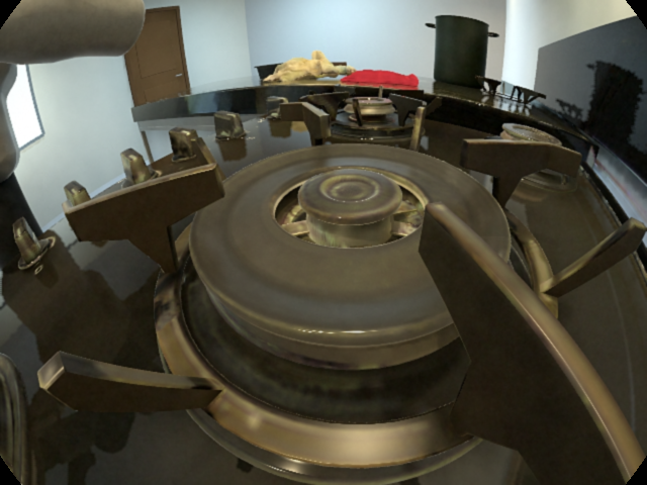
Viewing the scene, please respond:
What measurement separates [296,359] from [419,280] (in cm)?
4.2

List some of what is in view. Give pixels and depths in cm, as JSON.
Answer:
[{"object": "burner grate", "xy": [403, 98], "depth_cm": 26.3}, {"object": "dark stock pot", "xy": [453, 54], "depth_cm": 57.0}]

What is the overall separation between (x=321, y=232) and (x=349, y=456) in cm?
7.8

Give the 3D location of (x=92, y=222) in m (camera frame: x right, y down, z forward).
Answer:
(-0.096, -0.008, 0.082)

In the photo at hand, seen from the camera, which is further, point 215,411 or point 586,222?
point 586,222

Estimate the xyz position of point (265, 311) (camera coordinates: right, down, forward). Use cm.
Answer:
(-1.5, 1.7, 6.4)

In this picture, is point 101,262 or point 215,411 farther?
point 101,262

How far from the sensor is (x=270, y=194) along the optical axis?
0.117 metres

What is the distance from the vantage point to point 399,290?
72 millimetres

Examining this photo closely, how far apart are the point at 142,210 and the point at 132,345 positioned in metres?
0.064

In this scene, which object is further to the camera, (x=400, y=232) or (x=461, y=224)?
(x=400, y=232)

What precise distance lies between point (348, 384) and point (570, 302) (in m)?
0.128

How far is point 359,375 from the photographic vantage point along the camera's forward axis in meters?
0.079

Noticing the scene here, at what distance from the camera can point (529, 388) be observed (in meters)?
0.027

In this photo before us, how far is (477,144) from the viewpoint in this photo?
0.101 m

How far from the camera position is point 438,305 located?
0.206 feet

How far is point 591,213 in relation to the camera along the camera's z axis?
163 mm

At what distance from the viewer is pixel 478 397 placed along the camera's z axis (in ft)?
0.133
